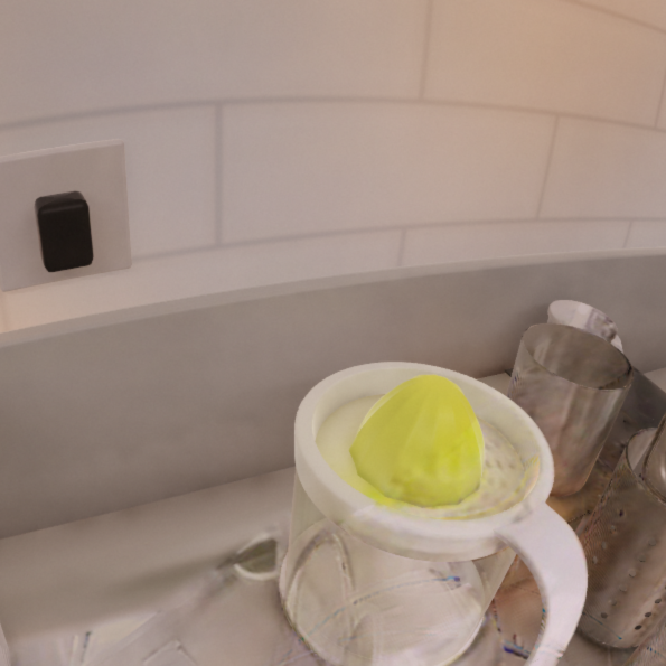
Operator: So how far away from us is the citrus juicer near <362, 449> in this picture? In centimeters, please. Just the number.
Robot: 36.4
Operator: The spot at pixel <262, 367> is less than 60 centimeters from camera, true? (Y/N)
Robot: Y.
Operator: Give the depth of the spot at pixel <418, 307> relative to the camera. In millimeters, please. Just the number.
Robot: 526
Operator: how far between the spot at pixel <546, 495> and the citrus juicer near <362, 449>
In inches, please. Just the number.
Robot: 4.3
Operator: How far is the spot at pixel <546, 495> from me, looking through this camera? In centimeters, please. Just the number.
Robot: 33.5
